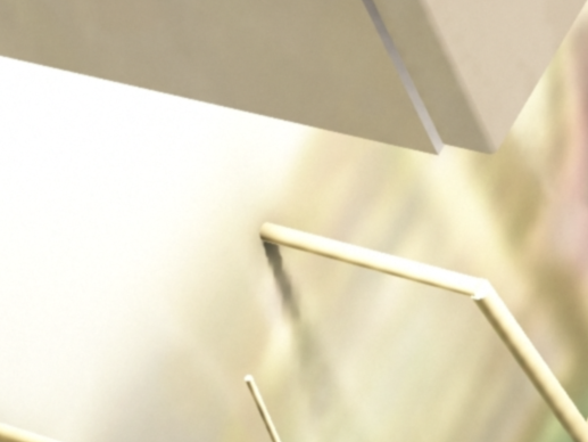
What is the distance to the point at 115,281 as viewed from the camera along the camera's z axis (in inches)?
51.49

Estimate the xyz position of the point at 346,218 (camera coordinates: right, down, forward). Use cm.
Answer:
(2.3, -0.1, 143.6)

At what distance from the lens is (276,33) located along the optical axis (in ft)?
2.89

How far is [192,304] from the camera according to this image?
1355 millimetres

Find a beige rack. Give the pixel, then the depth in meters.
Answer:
[523,350], 1.358 meters

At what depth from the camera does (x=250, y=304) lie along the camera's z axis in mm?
1389

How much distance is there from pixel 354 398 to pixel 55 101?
277 millimetres

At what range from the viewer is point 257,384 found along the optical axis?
140.5 cm

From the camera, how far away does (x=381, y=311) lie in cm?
147.5

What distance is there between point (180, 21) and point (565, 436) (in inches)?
30.48

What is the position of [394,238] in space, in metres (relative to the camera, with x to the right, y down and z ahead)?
(0.045, 0.008, 1.472)

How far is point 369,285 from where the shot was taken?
1462mm

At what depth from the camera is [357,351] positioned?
4.808ft
